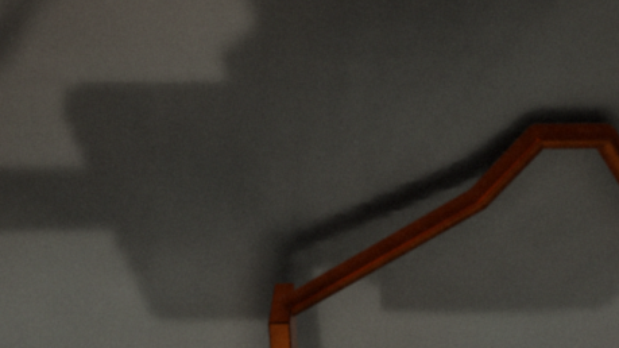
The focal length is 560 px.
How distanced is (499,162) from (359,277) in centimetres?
3.3

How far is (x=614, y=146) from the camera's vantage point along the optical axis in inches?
3.58

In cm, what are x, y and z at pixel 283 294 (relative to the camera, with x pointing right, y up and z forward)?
(-0.5, -2.4, 11.2)

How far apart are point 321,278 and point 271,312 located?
0.01m

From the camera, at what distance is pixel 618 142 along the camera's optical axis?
0.298 ft

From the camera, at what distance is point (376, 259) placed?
4.05 inches

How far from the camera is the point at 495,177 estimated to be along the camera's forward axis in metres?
0.10

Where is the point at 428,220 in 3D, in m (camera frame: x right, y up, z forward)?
(0.021, -0.008, 0.100)

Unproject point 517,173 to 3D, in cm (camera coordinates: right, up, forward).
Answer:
(3.6, 0.0, 9.4)

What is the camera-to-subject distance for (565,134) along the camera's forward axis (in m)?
0.09

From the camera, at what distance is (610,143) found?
0.09 meters

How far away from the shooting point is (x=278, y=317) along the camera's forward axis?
0.350ft

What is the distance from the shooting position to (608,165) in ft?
0.31

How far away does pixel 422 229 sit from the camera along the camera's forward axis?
0.10m
